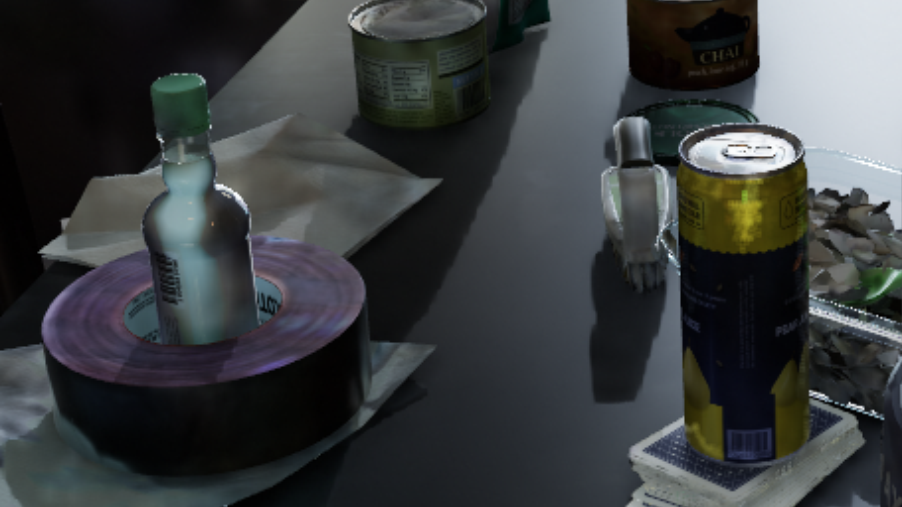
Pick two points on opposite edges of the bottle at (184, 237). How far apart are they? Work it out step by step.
Physical size ≈ 4.8 cm
Edges: (146, 243), (249, 228)
Size in pixels = sqrt((249 - 146)^2 + (243 - 228)^2) = 104 px
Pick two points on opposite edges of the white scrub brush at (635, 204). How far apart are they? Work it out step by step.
Physical size ≈ 3.8 cm
Edges: (601, 204), (672, 204)
Size in pixels = 672 - 601 = 71 px
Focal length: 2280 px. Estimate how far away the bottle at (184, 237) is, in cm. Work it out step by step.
Depth = focal length * physical size / size in pixels = 2280 * 4.8 / 104 = 105.2 cm
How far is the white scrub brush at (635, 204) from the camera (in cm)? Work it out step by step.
Depth = focal length * physical size / size in pixels = 2280 * 3.8 / 71 = 122.0 cm
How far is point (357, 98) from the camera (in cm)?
145.5
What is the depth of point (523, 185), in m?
1.32
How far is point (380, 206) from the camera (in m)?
1.29
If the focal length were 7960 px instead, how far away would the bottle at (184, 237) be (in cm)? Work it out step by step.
Depth = focal length * physical size / size in pixels = 7960 * 4.8 / 104 = 367.4 cm
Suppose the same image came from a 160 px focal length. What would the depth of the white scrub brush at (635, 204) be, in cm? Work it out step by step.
Depth = focal length * physical size / size in pixels = 160 * 3.8 / 71 = 8.6 cm
